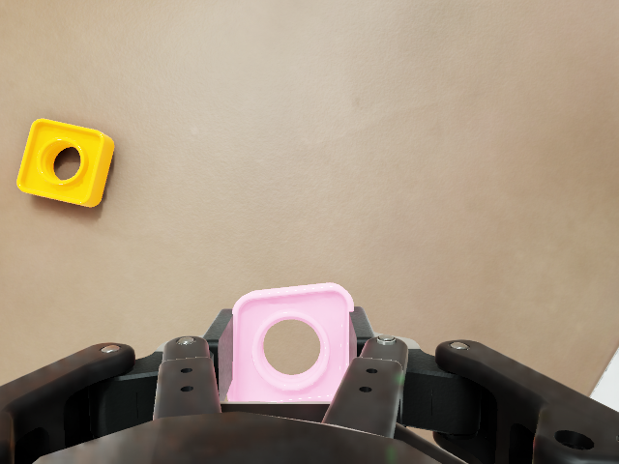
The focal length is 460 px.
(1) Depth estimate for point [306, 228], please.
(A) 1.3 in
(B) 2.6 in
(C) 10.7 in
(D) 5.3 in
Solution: C
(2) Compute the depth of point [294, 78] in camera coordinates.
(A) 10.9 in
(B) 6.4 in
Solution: A
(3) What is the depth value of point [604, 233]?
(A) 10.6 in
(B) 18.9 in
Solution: A
